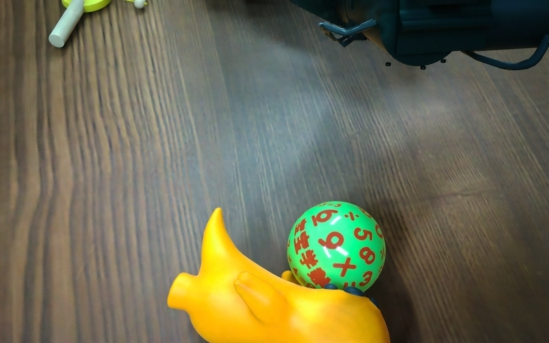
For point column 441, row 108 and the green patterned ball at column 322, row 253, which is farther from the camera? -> Point column 441, row 108.
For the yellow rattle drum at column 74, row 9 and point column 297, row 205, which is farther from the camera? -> The yellow rattle drum at column 74, row 9.
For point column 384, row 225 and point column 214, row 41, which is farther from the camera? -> Point column 214, row 41.
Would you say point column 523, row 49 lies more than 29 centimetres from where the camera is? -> Yes.
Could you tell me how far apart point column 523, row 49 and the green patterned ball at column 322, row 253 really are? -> 33.5 centimetres.
